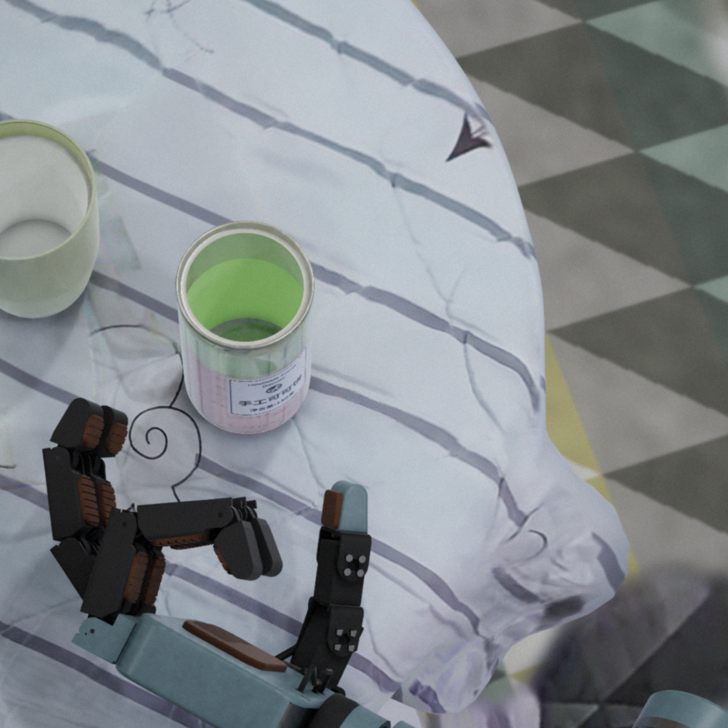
Prompt: Depth to the pale green cup at x=71, y=263, please. Measure in feet.
Response: Close to 4.3 ft.

Prompt: In this picture, how far from the camera is point x=83, y=644? Measure in feet.
Response: Around 3.8 ft.

Prompt: How far back from the lens is point x=53, y=472? Measure in feet.
Response: Looks like 4.1 ft.

Prompt: What's the depth of point x=122, y=441 in this frame? Measure in feet.
Response: About 4.2 ft.

Prompt: Which has the lower depth value, point x=191, y=650 or point x=214, y=295?
Response: Point x=191, y=650 sits closer.

Prompt: How far does the camera sit from point x=654, y=706? Measure in feet.
Response: Around 3.8 ft.

Prompt: Is point x=344, y=643 more distant from the camera than 6 ft?
Response: no

